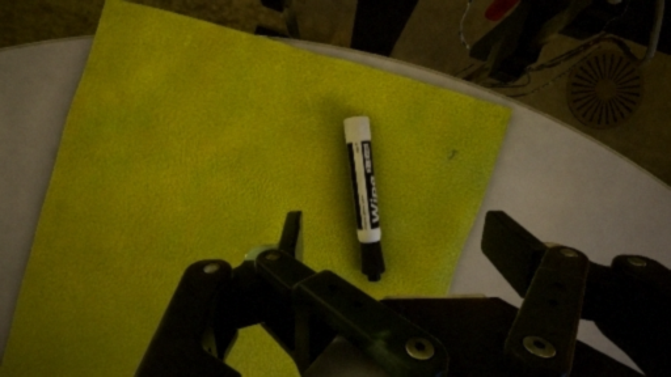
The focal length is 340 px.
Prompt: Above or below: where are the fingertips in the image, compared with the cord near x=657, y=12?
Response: Below.

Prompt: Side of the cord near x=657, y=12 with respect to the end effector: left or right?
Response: Right.

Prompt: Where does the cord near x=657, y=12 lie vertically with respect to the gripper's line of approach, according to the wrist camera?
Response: Up 4.1 inches.

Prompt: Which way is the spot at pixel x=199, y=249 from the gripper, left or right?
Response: Left.

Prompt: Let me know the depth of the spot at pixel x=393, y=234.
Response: Approximately 10.5 inches.

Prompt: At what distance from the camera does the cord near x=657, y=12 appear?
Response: Approximately 8.7 inches.

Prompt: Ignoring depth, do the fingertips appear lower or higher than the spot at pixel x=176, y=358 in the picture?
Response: Higher.

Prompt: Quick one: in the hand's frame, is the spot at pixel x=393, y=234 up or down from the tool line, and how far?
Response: Down 2.1 inches.

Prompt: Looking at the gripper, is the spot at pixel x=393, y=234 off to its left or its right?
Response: Right.

